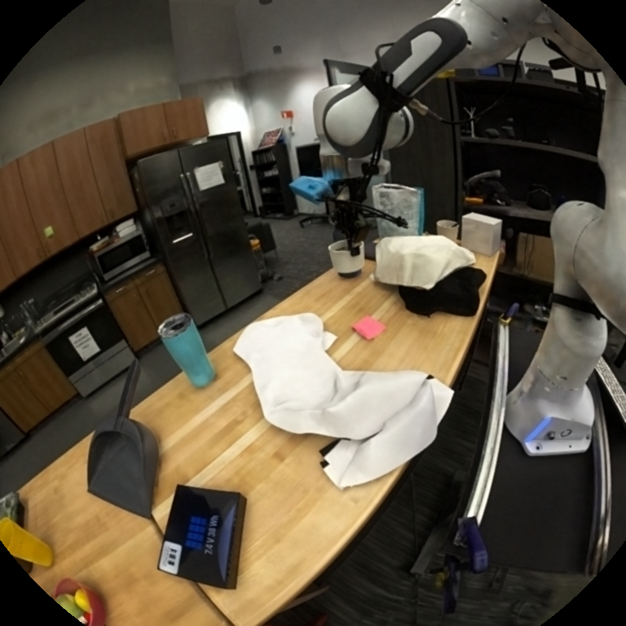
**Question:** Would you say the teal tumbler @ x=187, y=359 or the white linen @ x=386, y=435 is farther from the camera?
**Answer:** the teal tumbler

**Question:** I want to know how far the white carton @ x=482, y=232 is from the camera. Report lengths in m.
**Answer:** 0.947 metres

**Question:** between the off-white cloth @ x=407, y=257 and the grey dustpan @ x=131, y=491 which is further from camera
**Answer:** the off-white cloth

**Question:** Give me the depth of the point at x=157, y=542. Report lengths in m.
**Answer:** 0.294 metres

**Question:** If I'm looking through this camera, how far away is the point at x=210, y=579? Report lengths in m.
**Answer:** 0.228 metres

